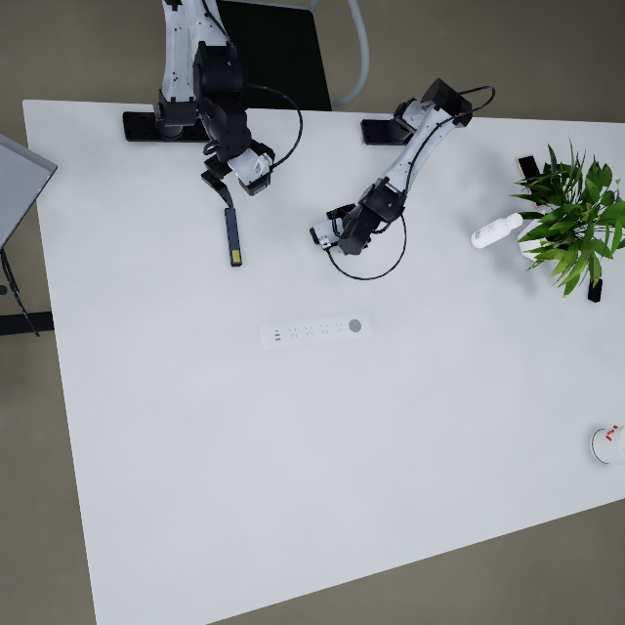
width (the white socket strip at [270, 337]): 0.06 m
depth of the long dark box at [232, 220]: 1.41 m
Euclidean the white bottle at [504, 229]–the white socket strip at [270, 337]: 0.69 m
